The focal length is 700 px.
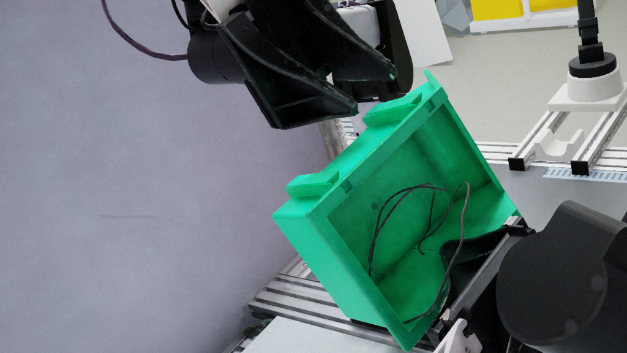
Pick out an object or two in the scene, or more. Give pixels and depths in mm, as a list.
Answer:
- thin dark cable (433, 306): 466 mm

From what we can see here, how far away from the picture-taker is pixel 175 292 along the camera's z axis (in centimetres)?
110.2

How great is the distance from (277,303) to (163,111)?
0.377m

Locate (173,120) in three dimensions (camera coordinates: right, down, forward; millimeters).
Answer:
(-216, -86, 1081)

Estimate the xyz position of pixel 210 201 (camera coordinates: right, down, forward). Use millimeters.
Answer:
(-169, 42, 1146)

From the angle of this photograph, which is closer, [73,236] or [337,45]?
[337,45]

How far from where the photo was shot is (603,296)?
0.293 metres

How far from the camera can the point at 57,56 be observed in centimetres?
93.1

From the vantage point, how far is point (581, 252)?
31.0 cm

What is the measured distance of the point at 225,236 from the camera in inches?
46.30

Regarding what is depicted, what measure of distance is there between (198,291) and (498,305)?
2.820 feet

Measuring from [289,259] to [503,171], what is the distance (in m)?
0.455

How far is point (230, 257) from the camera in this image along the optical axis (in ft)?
3.894

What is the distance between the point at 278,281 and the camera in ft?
4.096

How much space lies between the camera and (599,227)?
1.013ft

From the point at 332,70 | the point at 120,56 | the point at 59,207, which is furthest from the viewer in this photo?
the point at 120,56

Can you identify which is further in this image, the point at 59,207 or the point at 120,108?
the point at 120,108

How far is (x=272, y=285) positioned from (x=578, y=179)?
0.584 m
